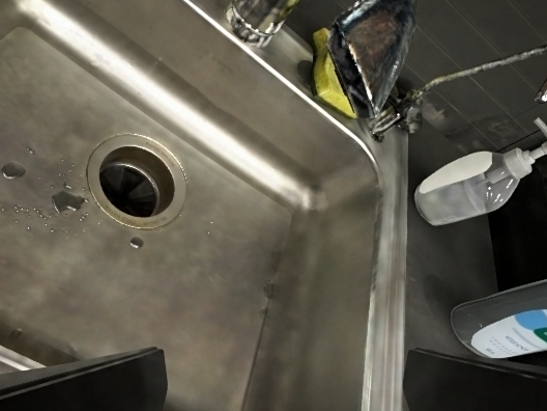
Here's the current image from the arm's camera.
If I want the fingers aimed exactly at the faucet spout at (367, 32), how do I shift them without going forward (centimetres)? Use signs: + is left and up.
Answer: [-4.9, +4.8]
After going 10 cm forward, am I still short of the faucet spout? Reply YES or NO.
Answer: YES
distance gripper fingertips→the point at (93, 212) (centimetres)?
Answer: 39.2
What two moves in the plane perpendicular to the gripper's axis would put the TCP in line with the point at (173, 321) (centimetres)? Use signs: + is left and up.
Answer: [+9.5, -24.0]
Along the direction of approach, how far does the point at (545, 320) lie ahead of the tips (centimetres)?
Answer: 25.1
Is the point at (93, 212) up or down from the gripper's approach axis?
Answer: down
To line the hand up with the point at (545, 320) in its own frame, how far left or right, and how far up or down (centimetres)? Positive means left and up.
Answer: [-25.7, -22.1]
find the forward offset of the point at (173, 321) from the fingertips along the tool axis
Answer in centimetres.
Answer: 27.0
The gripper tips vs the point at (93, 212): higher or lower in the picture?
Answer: lower
